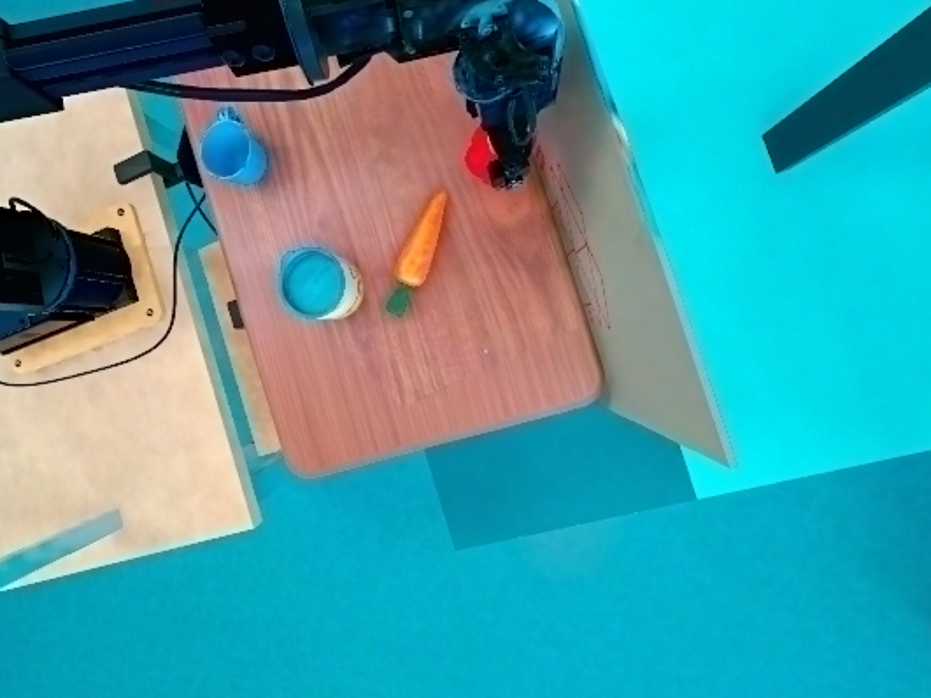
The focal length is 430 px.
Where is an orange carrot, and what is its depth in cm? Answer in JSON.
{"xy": [430, 227], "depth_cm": 40.0}
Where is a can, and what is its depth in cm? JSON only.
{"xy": [351, 270], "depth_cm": 40.8}
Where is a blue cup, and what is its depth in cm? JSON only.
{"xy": [230, 153], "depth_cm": 45.1}
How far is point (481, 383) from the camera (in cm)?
41.4
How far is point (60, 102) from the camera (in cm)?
19.9
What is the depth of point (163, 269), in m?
0.49
